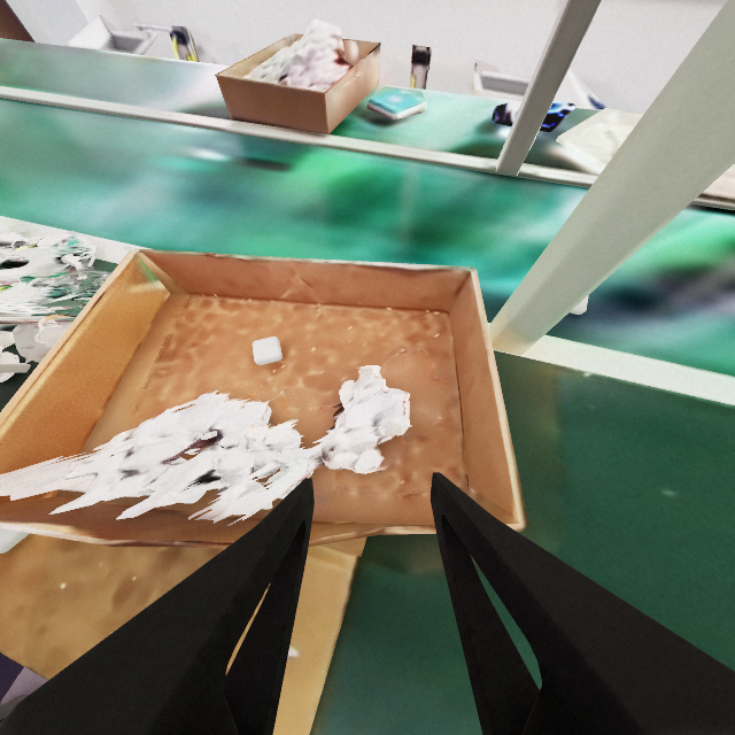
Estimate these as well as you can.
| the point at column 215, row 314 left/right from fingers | Left by 19.5 centimetres. |
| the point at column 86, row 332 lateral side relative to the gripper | Left. |
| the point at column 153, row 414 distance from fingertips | 27.6 centimetres. |
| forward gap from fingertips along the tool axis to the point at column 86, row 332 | 15.8 centimetres. |
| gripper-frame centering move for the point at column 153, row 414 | Left by 22.4 centimetres / down by 5.2 centimetres. |
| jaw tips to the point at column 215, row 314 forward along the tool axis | 24.9 centimetres. |
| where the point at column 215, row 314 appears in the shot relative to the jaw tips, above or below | Above. |
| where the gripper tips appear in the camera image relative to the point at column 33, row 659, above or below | Above. |
